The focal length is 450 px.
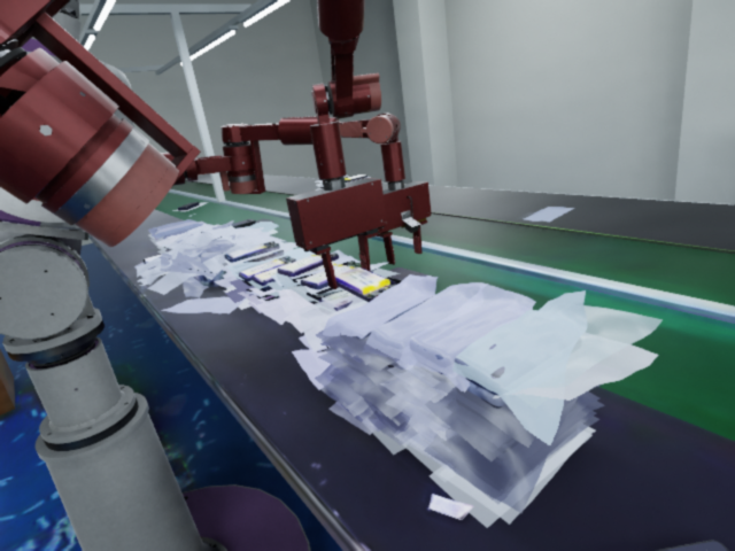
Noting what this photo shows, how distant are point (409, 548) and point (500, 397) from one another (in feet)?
0.57

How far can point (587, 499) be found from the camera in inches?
18.54

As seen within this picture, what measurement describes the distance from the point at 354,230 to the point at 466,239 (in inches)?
27.72

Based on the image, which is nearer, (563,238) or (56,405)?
(56,405)

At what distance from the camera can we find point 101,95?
322 mm

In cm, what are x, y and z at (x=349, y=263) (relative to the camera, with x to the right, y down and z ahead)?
(-3.9, -2.7, 100.6)

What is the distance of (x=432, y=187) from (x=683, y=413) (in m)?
1.79

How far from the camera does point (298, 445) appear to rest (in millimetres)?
611

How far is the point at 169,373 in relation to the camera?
2348 millimetres

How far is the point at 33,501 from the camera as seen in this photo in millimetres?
1613

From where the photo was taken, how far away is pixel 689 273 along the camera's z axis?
0.95m

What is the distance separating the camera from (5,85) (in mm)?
277

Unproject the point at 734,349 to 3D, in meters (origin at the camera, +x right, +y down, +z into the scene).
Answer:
(0.555, 0.112, 0.689)

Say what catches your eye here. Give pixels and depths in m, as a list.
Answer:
- open power bank (353,282): 0.772 m
- pale plastic wrapping (544,336): 0.498 m

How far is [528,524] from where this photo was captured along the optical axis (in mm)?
454

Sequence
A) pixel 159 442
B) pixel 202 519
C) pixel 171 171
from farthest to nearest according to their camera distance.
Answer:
pixel 202 519
pixel 159 442
pixel 171 171

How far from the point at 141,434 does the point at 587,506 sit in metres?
0.65

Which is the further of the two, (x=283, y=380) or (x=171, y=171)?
(x=283, y=380)
